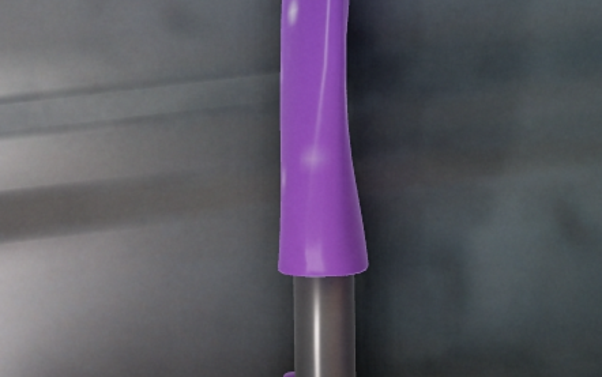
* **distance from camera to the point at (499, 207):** 108 millimeters
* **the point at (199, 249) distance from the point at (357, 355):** 24 millimeters
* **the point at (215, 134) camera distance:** 112 millimeters
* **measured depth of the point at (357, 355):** 109 millimeters
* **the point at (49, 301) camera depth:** 111 millimeters
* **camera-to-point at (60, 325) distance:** 111 millimeters
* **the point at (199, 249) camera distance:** 110 millimeters
